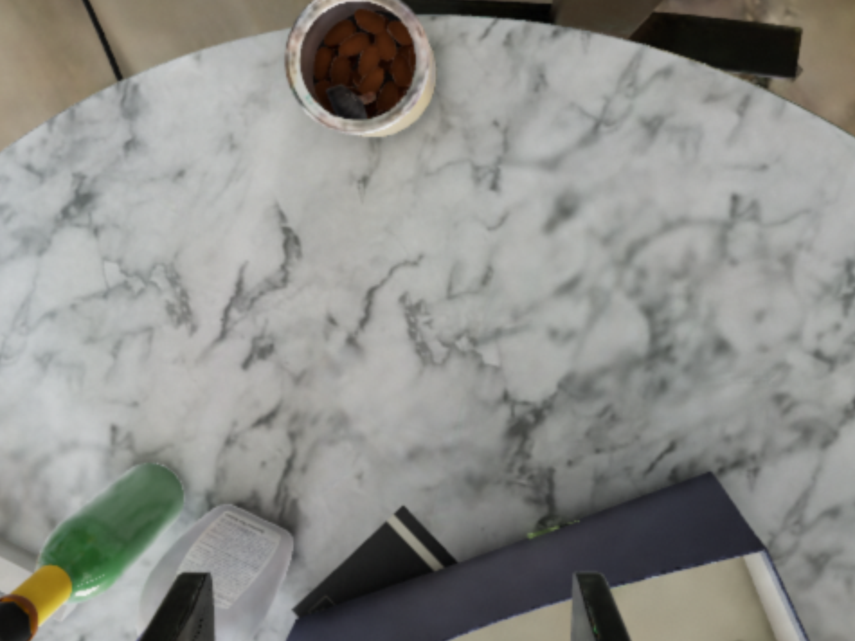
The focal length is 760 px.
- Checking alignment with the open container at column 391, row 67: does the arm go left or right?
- Left.
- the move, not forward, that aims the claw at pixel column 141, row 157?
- 18.9 cm to the left and 8.7 cm up.
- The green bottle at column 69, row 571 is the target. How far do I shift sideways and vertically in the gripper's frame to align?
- 18.9 cm to the left and 13.5 cm down.
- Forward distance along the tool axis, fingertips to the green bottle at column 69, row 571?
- About 21.9 cm.
